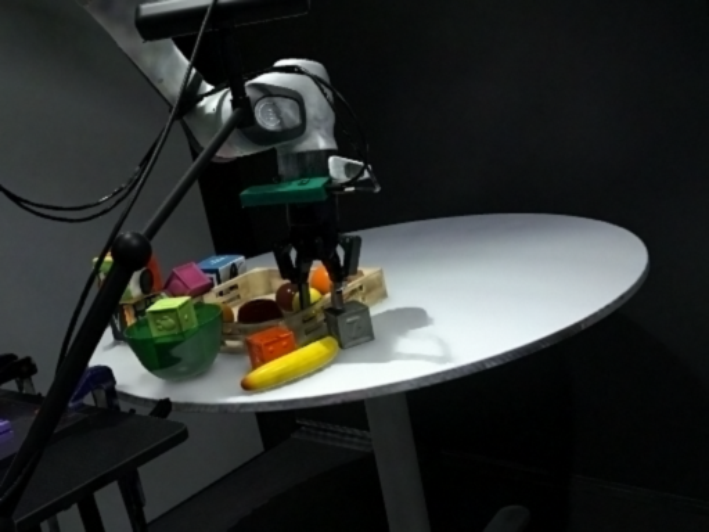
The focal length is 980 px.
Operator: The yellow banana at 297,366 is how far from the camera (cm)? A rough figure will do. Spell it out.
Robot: one hundred thirty-seven centimetres
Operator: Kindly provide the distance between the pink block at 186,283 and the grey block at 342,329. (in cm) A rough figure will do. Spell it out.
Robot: thirty-eight centimetres
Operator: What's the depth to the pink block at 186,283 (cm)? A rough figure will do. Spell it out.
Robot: one hundred seventy-one centimetres
